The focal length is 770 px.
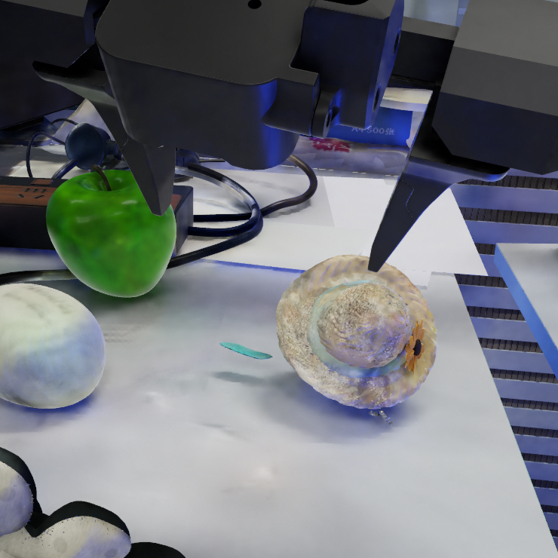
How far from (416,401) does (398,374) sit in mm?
31

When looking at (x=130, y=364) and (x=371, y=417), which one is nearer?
(x=371, y=417)

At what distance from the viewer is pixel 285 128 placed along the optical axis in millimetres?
180

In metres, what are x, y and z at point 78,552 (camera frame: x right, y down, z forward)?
(-0.052, 0.071, 0.194)

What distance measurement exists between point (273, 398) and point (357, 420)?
0.141 feet

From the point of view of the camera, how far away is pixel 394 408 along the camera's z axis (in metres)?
0.372

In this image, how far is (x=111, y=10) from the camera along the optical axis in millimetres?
182

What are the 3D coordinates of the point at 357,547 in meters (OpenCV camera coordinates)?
(0.029, 0.099, 0.282)

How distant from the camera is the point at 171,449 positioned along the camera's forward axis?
0.332 m

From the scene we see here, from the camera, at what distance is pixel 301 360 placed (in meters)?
0.351

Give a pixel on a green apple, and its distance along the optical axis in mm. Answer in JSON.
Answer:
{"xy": [115, 242], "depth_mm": 440}

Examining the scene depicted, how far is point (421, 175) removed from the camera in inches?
9.78

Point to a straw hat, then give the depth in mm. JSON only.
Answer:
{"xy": [375, 364], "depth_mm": 344}

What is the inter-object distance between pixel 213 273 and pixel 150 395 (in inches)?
6.31

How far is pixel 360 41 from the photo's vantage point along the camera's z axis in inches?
6.63

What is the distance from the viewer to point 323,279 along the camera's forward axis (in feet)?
1.221

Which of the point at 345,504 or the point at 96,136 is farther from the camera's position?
the point at 96,136

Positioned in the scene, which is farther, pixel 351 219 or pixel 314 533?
pixel 351 219

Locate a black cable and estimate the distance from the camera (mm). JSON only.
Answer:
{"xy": [190, 231], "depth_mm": 568}

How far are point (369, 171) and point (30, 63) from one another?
370 mm
